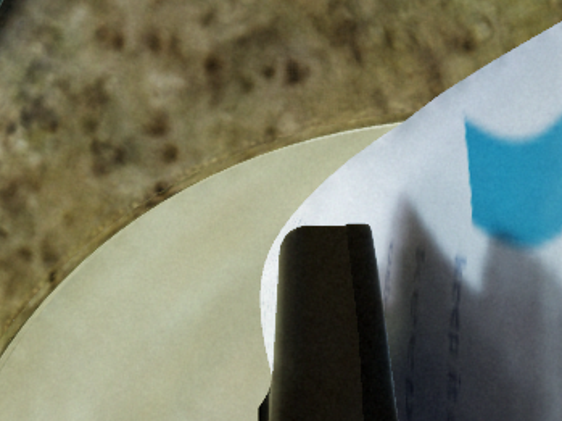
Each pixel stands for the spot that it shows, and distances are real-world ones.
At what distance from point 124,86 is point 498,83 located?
25.2 centimetres

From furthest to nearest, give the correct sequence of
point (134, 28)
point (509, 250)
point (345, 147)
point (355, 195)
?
1. point (345, 147)
2. point (134, 28)
3. point (355, 195)
4. point (509, 250)

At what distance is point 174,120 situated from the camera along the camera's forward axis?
0.30 metres

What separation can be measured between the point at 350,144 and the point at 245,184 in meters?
0.05

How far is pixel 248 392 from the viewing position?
430 millimetres

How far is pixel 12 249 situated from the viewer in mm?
306

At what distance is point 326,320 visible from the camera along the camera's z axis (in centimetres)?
6.1

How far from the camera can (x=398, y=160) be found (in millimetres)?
85

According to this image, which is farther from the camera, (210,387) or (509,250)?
(210,387)

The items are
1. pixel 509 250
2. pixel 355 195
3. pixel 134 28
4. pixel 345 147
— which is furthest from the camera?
pixel 345 147

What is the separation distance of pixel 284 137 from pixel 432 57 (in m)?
0.05

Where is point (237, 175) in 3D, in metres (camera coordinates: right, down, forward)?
(-0.016, -0.013, 0.389)

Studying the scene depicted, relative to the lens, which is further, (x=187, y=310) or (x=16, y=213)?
(x=187, y=310)

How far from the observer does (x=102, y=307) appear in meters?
0.39

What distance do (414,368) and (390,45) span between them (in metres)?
0.24

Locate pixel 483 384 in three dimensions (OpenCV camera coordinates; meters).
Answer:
(0.012, 0.010, 0.061)

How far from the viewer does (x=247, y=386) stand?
430 millimetres

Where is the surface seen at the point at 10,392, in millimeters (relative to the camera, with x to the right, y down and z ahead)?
(-92, 62, 362)

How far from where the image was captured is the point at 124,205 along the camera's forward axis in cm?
30.5

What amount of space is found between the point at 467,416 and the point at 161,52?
252 millimetres

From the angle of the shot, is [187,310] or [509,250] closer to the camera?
[509,250]

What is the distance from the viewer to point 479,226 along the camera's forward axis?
0.06 meters
